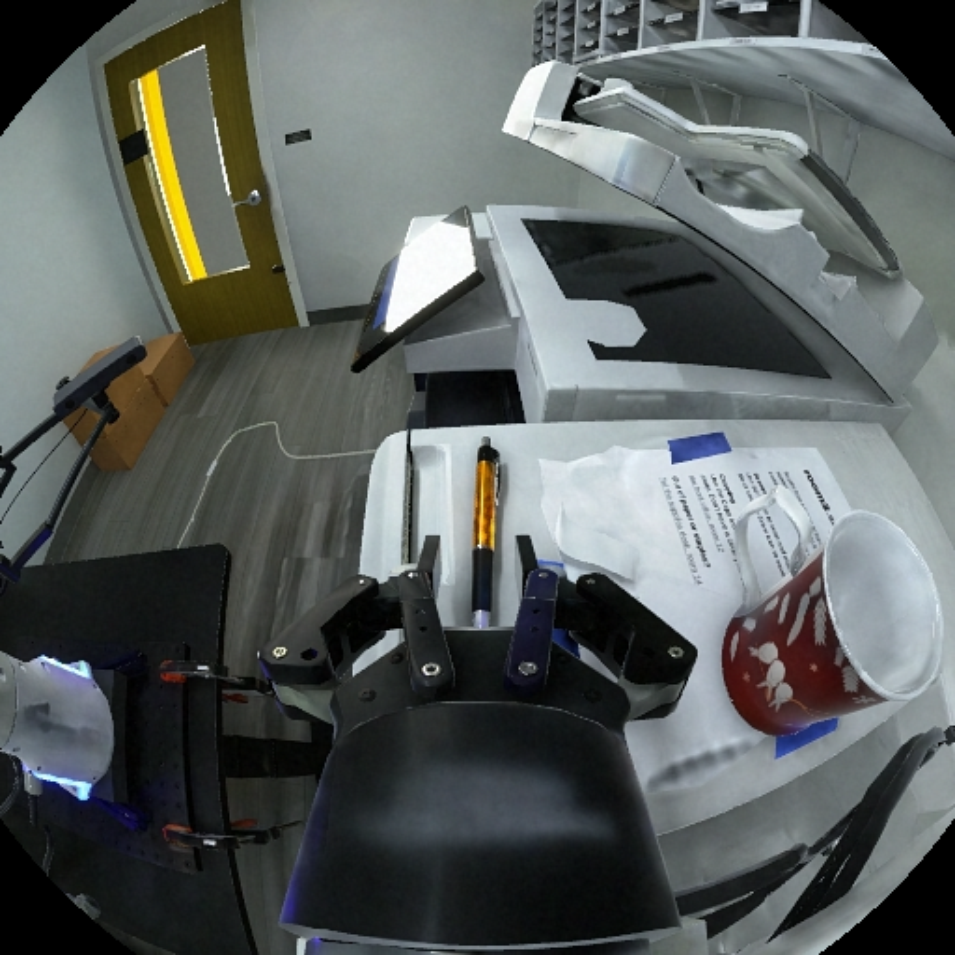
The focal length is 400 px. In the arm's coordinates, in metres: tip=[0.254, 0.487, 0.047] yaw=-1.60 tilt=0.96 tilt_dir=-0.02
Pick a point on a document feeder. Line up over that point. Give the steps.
Document feeder: at (832, 284)
Spot straight below the gripper: (478, 564)
Gap right in the image ≈ 0.309 m
Gap up in the image ≈ 0.176 m
Image right, in the arm's axes = (cos(yaw), sin(yaw)) = (cos(-1.60), sin(-1.60)) = (-0.029, -1.000)
Image up, in the arm's axes = (-sin(yaw), cos(yaw)) = (1.000, -0.029)
Move = gap right × image right + gap up × image up = 0.309 × (-0.029, -1.000) + 0.176 × (1.000, -0.029) = (0.167, -0.314) m
Goal = tip + move = (0.254, 0.487) + (0.167, -0.314) = (0.421, 0.173) m
Length of the move = √(0.167² + (-0.314)²) = 0.356 m
Lined up already (within 0.02 m)? 0.356 ≥ 0.02, so no
